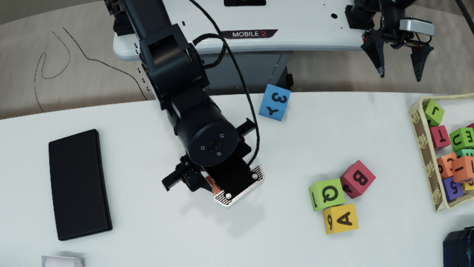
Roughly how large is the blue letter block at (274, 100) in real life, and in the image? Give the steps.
Real size ≈ 7.0 cm
Edges: (269, 118), (279, 87)
Size in pixels = √((279 − 269)² + (118 − 87)²) = 33 px
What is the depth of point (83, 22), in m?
1.494
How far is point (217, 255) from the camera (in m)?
0.547
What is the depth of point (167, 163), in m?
0.584
